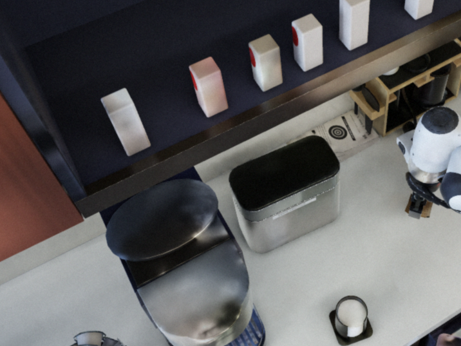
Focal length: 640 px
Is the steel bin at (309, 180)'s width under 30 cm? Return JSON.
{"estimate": true}

